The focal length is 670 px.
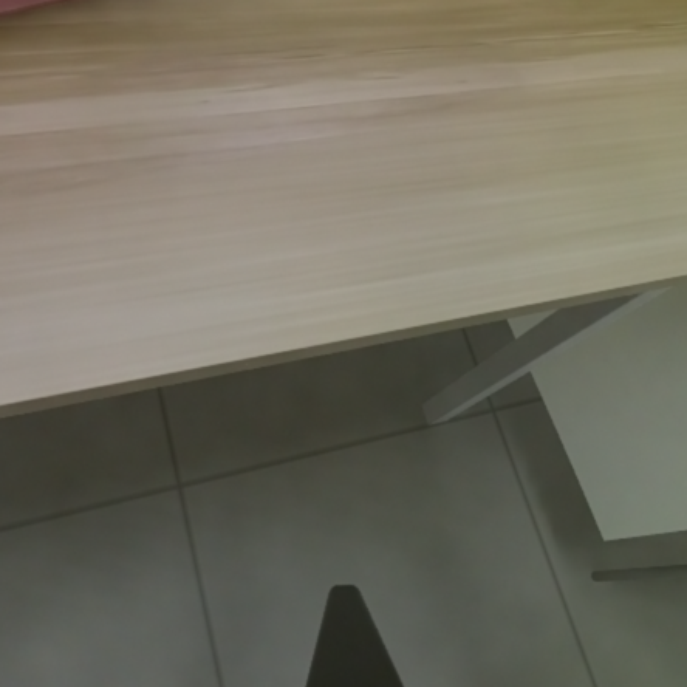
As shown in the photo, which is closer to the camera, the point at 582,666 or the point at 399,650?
the point at 399,650

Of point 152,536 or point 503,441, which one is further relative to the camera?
point 503,441

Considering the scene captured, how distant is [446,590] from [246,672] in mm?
354

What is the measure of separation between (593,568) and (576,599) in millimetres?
67

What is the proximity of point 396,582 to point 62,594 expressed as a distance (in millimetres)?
527

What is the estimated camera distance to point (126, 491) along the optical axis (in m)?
1.063

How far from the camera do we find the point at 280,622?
3.484 ft

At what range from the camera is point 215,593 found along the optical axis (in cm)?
104.9

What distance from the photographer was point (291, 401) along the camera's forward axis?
119.4cm

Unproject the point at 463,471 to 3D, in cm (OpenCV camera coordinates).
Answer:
(21.5, 23.1, 124.0)

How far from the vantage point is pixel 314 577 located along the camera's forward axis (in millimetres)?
1100

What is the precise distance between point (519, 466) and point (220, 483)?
1.817 ft

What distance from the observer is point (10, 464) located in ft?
3.371

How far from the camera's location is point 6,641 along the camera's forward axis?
0.947m

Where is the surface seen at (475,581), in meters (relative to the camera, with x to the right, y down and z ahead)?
(0.224, 0.406, 1.175)

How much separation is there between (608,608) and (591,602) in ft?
0.110

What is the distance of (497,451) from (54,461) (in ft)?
2.546

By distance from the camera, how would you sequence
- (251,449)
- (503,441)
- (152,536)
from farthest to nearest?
1. (503,441)
2. (251,449)
3. (152,536)

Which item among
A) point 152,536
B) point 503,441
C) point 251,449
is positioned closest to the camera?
point 152,536

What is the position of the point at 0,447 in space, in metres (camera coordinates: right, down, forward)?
(-0.539, 0.165, 1.032)

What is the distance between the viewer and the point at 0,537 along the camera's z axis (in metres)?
0.990

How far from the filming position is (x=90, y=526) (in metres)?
1.030
